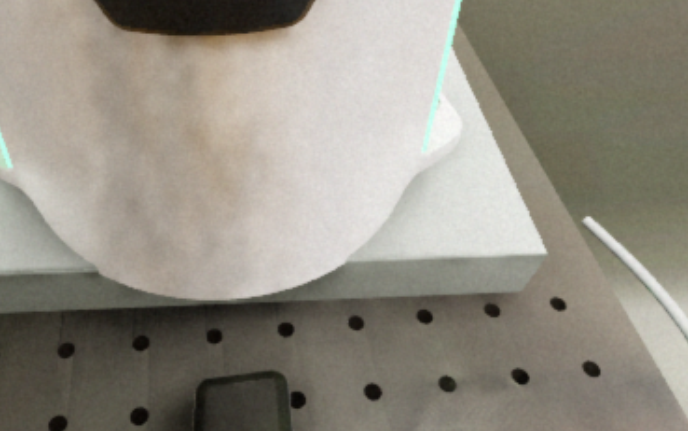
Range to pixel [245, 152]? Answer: 0.140 m.
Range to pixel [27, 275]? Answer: 0.165 m.
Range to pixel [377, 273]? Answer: 0.193 m.
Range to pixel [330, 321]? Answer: 0.199 m.
